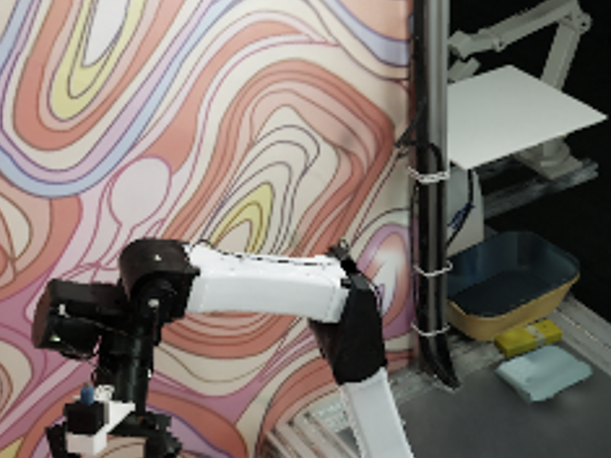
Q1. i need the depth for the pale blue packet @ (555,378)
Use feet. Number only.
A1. 6.2

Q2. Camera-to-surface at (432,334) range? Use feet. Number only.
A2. 6.2

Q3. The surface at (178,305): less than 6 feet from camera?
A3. Yes.

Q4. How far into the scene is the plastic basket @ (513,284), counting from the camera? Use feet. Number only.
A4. 7.0

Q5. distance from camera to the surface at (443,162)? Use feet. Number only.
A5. 5.7

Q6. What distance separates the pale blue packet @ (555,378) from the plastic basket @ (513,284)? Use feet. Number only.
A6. 0.8

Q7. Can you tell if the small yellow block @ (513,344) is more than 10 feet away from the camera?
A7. No.

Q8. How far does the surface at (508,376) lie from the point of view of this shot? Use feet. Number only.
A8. 6.3

